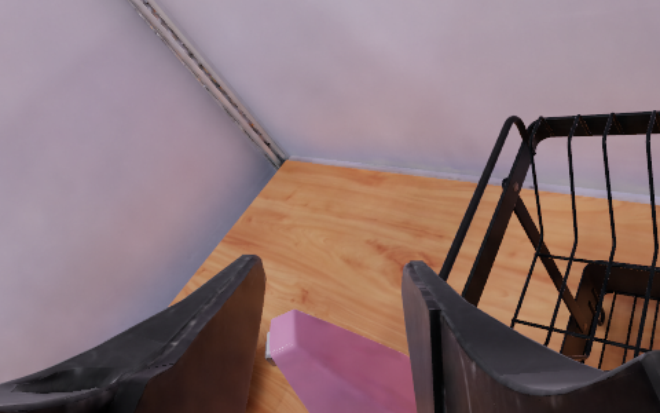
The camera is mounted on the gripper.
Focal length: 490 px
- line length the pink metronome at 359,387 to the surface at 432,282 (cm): 33.3
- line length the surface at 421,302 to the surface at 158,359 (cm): 5.6
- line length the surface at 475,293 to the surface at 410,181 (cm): 49.0
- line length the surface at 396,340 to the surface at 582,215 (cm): 25.8
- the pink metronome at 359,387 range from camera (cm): 42.6
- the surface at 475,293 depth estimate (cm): 28.2
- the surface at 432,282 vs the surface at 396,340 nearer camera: surface at 432,282
